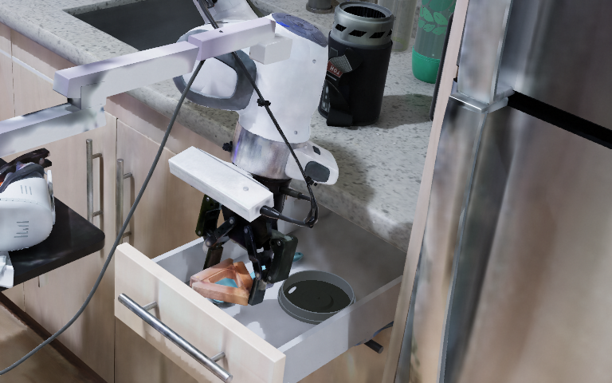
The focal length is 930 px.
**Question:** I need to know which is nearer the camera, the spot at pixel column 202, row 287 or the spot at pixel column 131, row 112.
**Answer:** The closer one is the spot at pixel column 202, row 287.

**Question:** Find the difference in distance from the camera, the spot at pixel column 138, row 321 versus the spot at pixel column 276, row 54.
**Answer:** Approximately 306 millimeters.

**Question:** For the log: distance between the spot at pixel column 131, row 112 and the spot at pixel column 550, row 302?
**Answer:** My estimate is 941 millimeters.

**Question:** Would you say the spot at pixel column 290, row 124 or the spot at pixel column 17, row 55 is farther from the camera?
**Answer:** The spot at pixel column 17, row 55 lies farther out.

